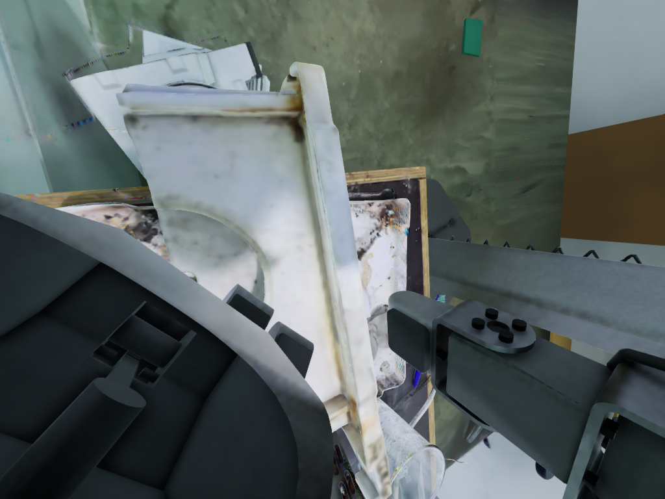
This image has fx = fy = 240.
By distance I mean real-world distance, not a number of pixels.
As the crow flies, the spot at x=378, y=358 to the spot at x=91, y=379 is 436 mm.
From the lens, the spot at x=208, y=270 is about 256 mm away.
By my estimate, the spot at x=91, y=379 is 28 mm from the camera.
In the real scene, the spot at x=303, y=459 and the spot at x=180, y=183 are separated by 214 mm, point to point.
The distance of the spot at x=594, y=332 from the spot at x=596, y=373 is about 605 mm.
